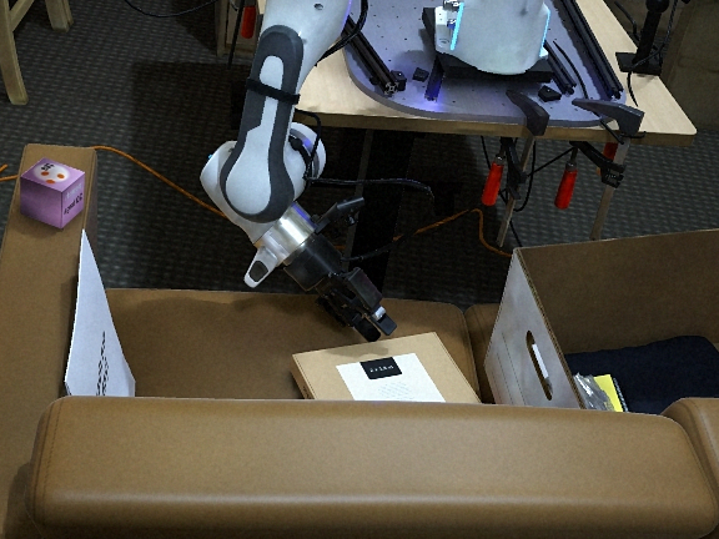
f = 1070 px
the white wedge at (96, 353) observed depth	1.25 metres.
the spot at pixel (456, 285) observed depth	2.51 metres.
the spot at pixel (293, 362) observed depth	1.48 metres.
the spot at pixel (117, 89) observed depth	2.97 metres.
the spot at pixel (273, 348) observed depth	1.55 metres.
the spot at pixel (75, 374) observed depth	1.14 metres.
estimated depth of the spot at pixel (111, 70)	3.04 metres.
